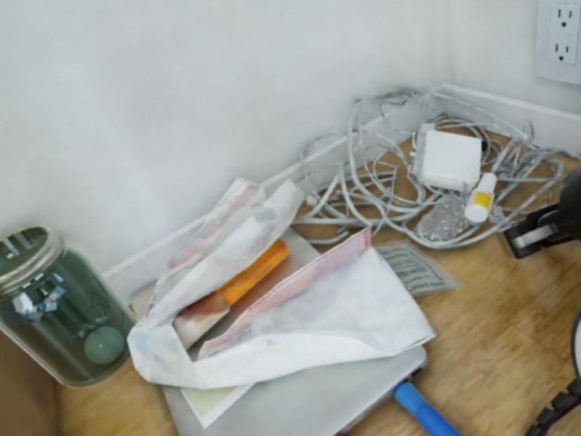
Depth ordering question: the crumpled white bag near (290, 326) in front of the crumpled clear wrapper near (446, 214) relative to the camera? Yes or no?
Yes.

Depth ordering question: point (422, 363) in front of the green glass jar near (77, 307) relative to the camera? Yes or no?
Yes.

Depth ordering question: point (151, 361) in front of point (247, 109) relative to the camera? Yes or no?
Yes.

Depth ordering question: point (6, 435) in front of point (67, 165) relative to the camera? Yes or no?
Yes.

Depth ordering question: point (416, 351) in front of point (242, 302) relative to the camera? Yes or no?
Yes.

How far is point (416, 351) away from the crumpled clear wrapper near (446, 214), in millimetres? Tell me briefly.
Just about 189 millimetres.

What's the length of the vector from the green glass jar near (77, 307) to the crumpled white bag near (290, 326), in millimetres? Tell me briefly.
They're about 210 millimetres apart.

